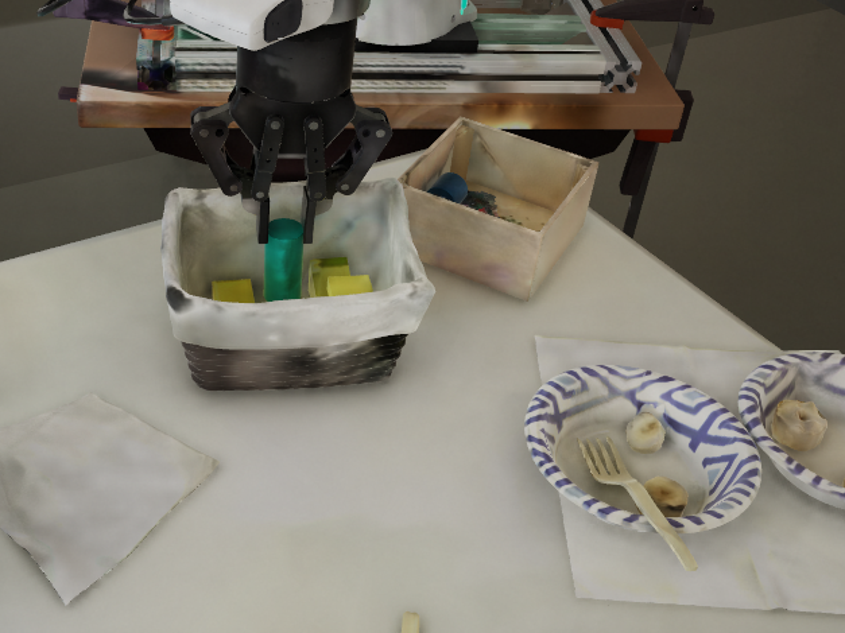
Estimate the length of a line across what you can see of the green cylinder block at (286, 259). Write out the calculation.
Physical size ~ 2.8 cm
Edge pixels: (264, 259), (303, 259)
Size in pixels = 303 - 264 = 39 px
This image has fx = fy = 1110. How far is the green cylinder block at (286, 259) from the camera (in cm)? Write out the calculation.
Distance = focal length * physical size / size in pixels = 1110 * 2.8 / 39 = 79.7 cm
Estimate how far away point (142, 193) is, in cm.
227.5
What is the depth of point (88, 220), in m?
2.188
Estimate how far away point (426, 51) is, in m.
1.118
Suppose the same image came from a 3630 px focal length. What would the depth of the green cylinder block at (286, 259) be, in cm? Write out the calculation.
Distance = focal length * physical size / size in pixels = 3630 * 2.8 / 39 = 260.6 cm
